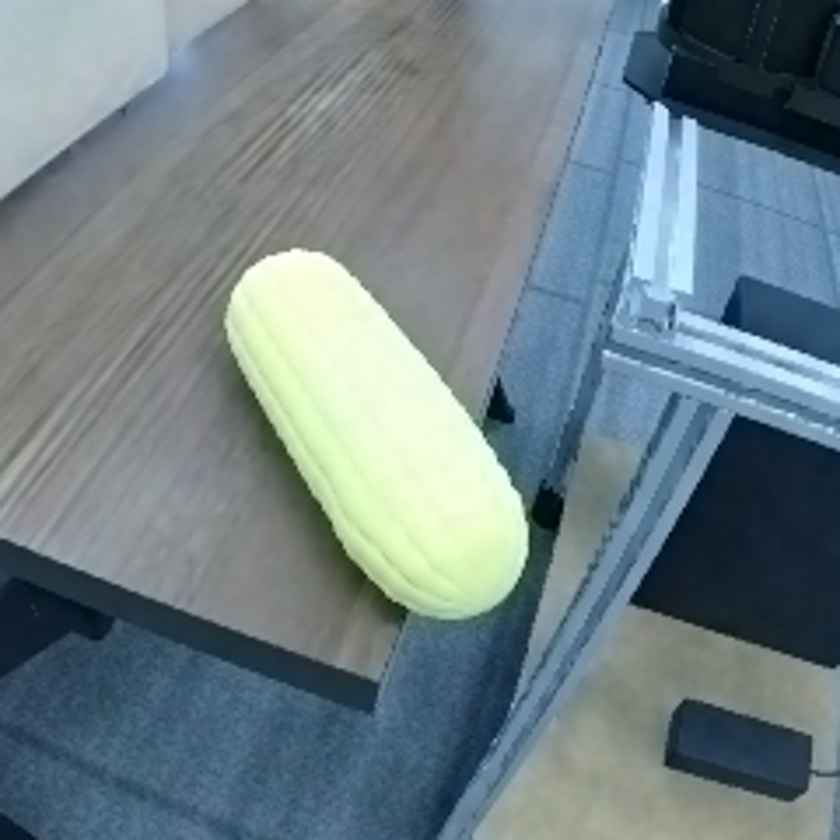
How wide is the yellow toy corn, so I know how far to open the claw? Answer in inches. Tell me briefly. About 1.3 in across.
